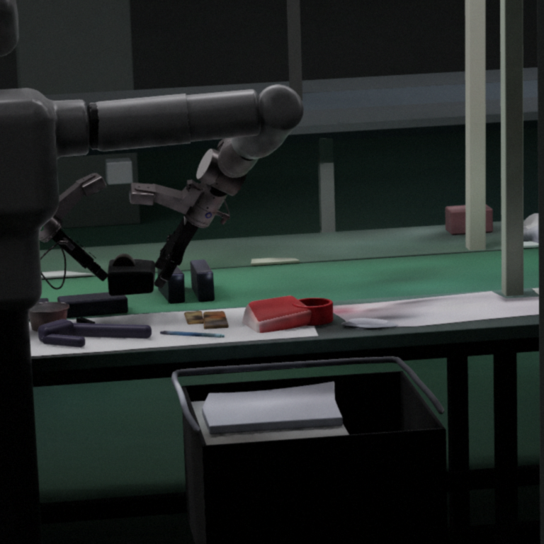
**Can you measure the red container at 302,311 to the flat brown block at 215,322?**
0.17 m.

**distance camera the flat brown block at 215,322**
4.31 m.

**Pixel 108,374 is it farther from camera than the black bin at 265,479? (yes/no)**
Yes.

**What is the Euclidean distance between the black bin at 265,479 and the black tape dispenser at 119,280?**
0.68 m.

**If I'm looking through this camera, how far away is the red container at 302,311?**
4.28 m.

